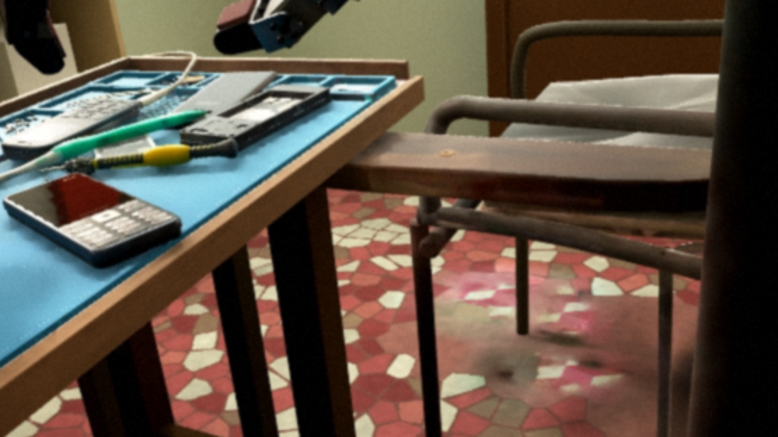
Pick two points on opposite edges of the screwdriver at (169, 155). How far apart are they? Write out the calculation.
Real size: about 12.6 cm
Edge pixels: (53, 167), (238, 148)
Size in the image = sqrt((238 - 53)^2 + (167 - 148)^2) = 186 px
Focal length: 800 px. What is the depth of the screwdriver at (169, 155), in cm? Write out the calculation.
Depth = focal length * real size / size in the image = 800 * 12.6 / 186 = 54.2 cm
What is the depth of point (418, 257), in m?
1.102
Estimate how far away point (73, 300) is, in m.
0.369
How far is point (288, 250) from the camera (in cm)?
65.7
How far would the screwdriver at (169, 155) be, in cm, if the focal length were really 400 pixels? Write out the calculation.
Depth = focal length * real size / size in the image = 400 * 12.6 / 186 = 27.1 cm
